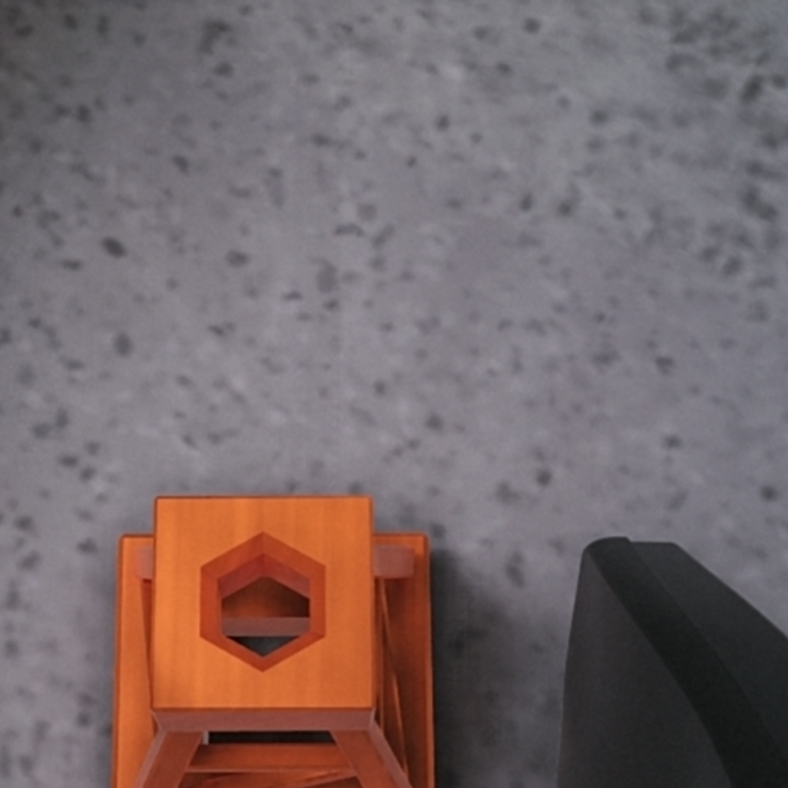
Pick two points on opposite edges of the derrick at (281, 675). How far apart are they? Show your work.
Physical size ≈ 3.0 cm
Opposite edges: (114, 675), (431, 675)
Size in the image = 431 − 114 = 317 px
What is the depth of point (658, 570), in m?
0.11
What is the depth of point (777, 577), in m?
0.18
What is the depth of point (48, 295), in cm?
18.7
